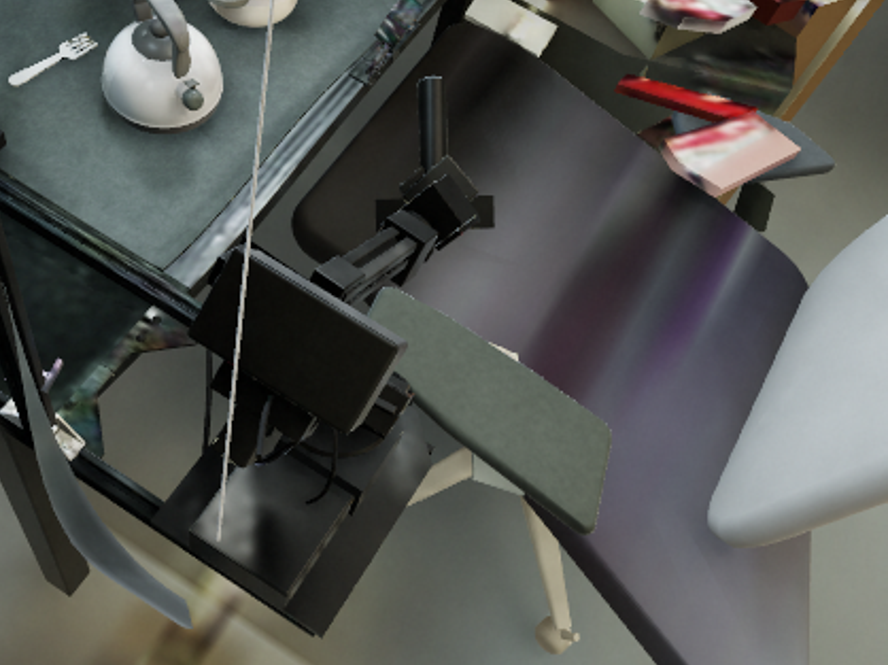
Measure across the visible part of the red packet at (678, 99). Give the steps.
Real size ≈ 16.7 cm
Edge pixels: (618, 84), (738, 115)
Apparent size = √((738 - 618)² + (115 - 84)²) = 124 px
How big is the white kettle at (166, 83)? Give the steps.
Real size ≈ 11.9 cm
Edge pixels: (121, 29), (201, 124)
Apparent size = √((201 - 121)² + (124 - 29)²) = 124 px
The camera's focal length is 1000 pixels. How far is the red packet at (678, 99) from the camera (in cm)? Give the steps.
Distance from the camera = focal length · real size / apparent size = 1000 · 16.7 / 124 = 134.7 cm
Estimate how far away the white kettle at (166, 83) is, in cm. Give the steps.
Distance from the camera = focal length · real size / apparent size = 1000 · 11.9 / 124 = 96.0 cm
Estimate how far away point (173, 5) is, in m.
0.927
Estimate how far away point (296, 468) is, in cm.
79.5
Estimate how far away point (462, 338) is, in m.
1.003
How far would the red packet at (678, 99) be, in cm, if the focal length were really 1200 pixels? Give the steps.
Distance from the camera = focal length · real size / apparent size = 1200 · 16.7 / 124 = 161.6 cm
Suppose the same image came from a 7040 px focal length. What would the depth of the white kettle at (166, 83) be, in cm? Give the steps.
Distance from the camera = focal length · real size / apparent size = 7040 · 11.9 / 124 = 675.6 cm
